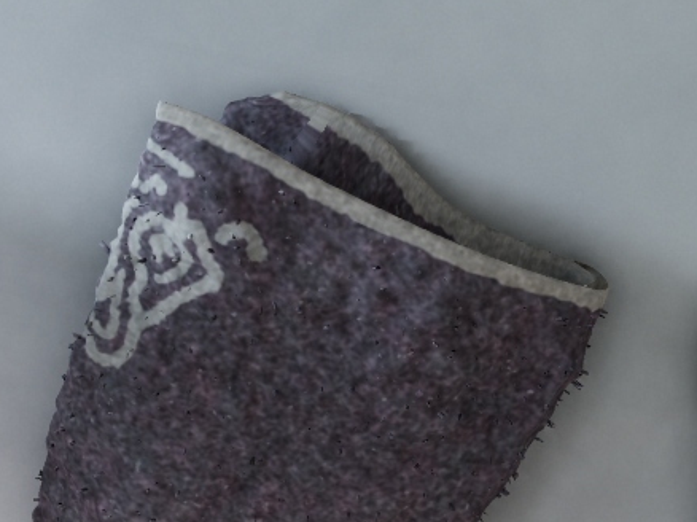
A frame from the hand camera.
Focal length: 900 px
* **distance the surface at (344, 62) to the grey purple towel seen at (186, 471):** 0.147 m
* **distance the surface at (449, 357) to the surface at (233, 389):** 0.071 m
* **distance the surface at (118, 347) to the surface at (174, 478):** 0.048 m
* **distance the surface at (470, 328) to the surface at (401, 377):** 0.027 m
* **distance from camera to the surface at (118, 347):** 0.294 m
